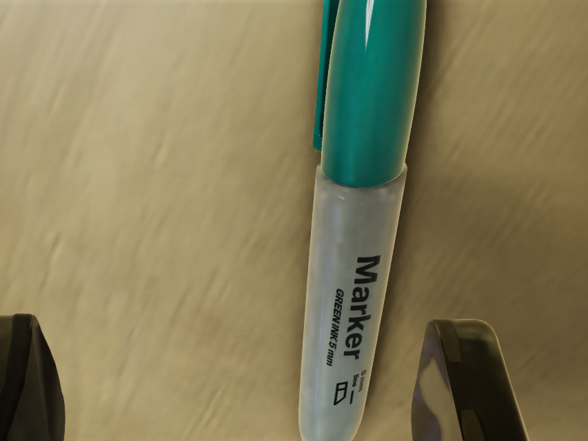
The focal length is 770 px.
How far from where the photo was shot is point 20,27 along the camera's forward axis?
0.163 meters

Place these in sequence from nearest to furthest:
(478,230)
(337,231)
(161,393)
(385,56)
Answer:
(385,56) < (337,231) < (478,230) < (161,393)

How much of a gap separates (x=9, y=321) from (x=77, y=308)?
118mm

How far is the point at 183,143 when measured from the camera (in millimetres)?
178

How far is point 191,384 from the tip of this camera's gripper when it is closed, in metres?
0.123

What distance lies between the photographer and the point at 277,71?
16.9 cm

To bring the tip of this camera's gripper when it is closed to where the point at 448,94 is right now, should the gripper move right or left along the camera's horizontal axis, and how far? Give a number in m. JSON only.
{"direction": "right", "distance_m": 0.042}

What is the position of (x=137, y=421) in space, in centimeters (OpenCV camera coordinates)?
(-4.5, 5.8, 22.2)

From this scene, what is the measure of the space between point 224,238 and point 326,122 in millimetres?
47

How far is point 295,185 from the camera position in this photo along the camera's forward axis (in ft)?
0.603

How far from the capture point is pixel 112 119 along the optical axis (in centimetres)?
17.4

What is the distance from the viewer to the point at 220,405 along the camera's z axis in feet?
0.718

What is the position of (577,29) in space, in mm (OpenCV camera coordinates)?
(61, -41, 166)

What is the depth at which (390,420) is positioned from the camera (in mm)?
223

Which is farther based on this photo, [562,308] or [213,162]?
[562,308]

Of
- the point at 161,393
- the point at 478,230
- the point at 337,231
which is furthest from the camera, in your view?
the point at 161,393

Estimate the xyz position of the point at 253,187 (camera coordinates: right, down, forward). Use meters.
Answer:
(-0.010, -0.008, 0.184)

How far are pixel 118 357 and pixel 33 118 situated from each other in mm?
71

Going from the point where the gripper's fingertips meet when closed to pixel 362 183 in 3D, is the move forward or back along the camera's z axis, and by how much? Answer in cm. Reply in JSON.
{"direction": "forward", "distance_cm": 6.4}

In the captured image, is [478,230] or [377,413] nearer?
[478,230]

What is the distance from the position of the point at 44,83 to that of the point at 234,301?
72 mm

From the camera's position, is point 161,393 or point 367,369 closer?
point 367,369

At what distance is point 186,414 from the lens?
22.1 cm

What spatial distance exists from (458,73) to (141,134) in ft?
0.239

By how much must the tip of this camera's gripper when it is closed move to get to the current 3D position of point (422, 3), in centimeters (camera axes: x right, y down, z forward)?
(3.2, -5.9, 5.1)

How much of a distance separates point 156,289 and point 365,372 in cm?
5.8

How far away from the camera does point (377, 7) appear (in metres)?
0.143
